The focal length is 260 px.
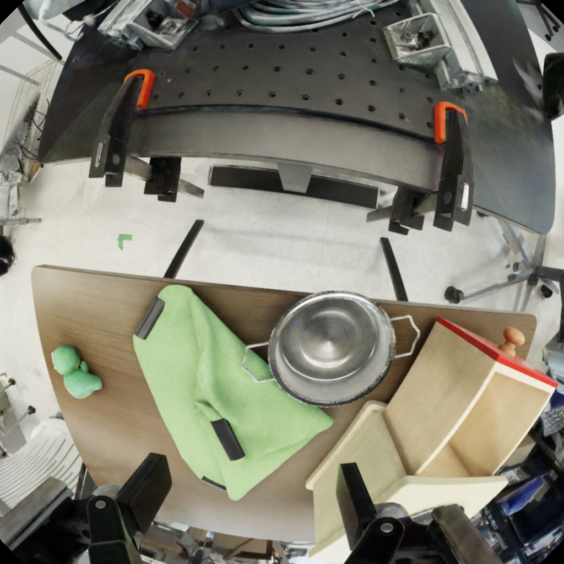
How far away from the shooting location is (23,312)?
3.381 ft

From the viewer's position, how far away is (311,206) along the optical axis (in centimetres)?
88.6

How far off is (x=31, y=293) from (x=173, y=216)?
105.2cm

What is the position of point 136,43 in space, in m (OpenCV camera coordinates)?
(-0.133, -0.217, 0.142)

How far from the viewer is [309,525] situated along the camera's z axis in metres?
0.284

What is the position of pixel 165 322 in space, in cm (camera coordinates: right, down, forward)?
(-10.6, 3.7, 22.1)

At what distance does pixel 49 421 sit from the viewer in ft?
1.820

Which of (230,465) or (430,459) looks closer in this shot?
(430,459)

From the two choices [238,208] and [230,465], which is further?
[238,208]

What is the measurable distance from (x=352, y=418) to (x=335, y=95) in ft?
0.957

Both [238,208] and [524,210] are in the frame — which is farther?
[238,208]

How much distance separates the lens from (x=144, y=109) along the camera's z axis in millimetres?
169

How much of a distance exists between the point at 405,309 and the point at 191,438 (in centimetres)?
26.3

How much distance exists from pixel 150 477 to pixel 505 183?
0.334 m

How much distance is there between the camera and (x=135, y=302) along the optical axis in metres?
0.222

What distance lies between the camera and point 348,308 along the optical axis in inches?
8.37

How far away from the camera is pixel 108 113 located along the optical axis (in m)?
0.140
